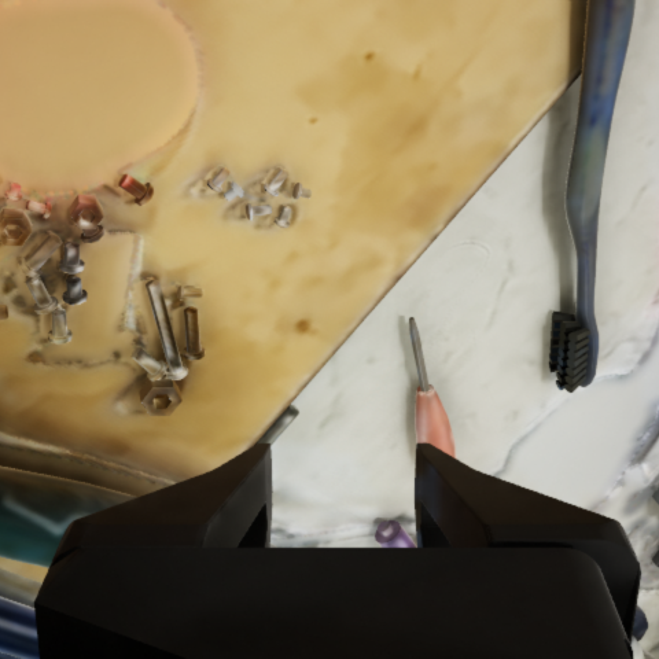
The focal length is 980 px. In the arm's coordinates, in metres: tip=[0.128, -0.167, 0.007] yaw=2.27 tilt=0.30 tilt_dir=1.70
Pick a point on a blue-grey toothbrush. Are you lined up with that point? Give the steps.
Blue-grey toothbrush: at (597, 70)
Going straight down, the gripper lands at: (265, 275)
Offset right in the picture ≈ 0.090 m
Offset up in the picture ≈ 0.055 m
Picture right, in the arm's axes = (cos(yaw), sin(yaw)) = (cos(2.27), sin(2.27)) = (-0.644, 0.765)
Picture up, in the arm's axes = (-sin(yaw), cos(yaw)) = (-0.765, -0.644)
Move = offset right × picture right + offset up × picture up = 0.090 × (-0.644, 0.765) + 0.055 × (-0.765, -0.644) = (-0.100, 0.033) m
New position = tip + move = (0.128, -0.167) + (-0.100, 0.033) = (0.028, -0.134) m
Length of the move = √((-0.100)² + 0.033²) = 0.105 m
Lined up (within 0.02 m)? 0.105 ≥ 0.02, so no
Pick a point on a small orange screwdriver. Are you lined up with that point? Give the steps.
Small orange screwdriver: at (427, 429)
Going straight down, the gripper lands at: (265, 275)
Offset right in the picture ≈ 0.050 m
Offset up in the picture ≈ -0.063 m
Picture right, in the arm's axes = (cos(yaw), sin(yaw)) = (cos(2.27), sin(2.27)) = (-0.644, 0.765)
Picture up, in the arm's axes = (-sin(yaw), cos(yaw)) = (-0.765, -0.644)
Move = offset right × picture right + offset up × picture up = 0.050 × (-0.644, 0.765) + (-0.063) × (-0.765, -0.644) = (0.016, 0.079) m
New position = tip + move = (0.128, -0.167) + (0.016, 0.079) = (0.144, -0.088) m
Length of the move = √(0.016² + 0.079²) = 0.081 m
Lined up (within 0.02 m)? 0.081 ≥ 0.02, so no
